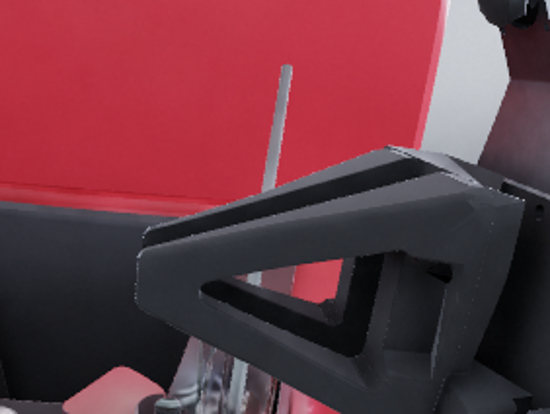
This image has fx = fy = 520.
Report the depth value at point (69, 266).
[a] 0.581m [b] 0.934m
[b] 0.934m
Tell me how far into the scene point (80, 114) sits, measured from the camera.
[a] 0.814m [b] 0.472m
[a] 0.814m
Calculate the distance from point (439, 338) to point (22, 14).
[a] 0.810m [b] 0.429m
[a] 0.810m
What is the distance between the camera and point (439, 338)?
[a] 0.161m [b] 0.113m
[b] 0.113m
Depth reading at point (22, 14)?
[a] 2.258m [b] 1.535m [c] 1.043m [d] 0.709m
[d] 0.709m
